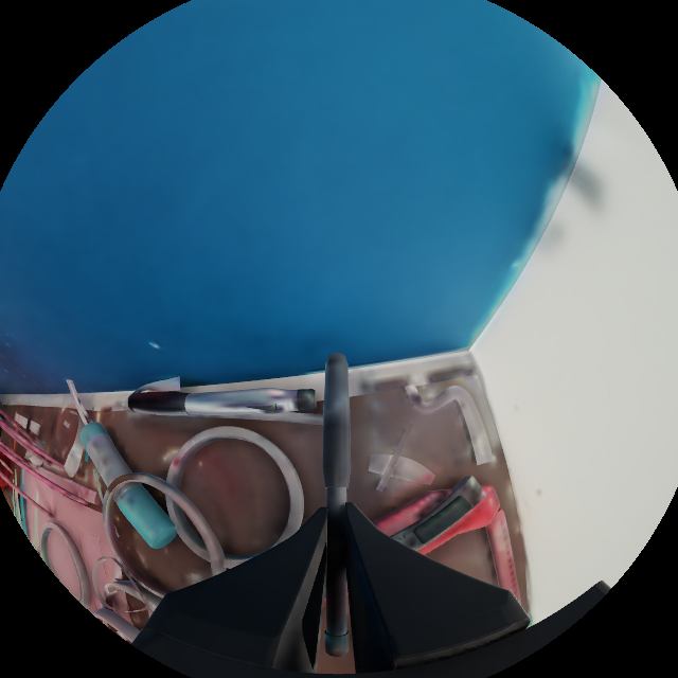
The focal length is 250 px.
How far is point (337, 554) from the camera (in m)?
0.068
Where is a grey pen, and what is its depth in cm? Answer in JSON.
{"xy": [337, 495], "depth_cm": 8.3}
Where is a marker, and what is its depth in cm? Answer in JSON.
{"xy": [262, 395], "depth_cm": 14.4}
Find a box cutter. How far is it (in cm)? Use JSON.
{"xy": [474, 501], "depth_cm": 10.5}
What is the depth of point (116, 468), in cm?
10.8
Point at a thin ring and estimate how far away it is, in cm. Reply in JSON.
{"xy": [217, 565], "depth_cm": 8.7}
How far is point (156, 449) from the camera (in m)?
0.137
